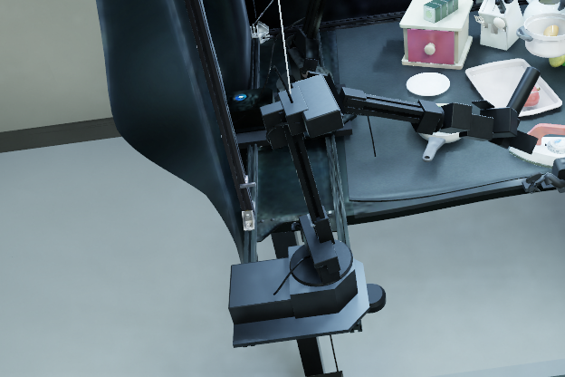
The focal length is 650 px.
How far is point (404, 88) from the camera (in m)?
1.52
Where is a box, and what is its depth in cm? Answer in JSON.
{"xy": [426, 46], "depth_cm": 152.6}
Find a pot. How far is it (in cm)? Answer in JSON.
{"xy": [532, 27], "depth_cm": 149.2}
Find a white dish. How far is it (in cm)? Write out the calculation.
Location: (422, 82)
Edges: (406, 84), (449, 84)
Apparent span = 449 - 406 = 43 px
Real span ≈ 10.0 cm
Depth = focal length × real span / apparent span = 650 × 10.0 / 43 = 151.2 cm
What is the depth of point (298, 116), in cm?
79.2
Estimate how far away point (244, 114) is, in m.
1.39
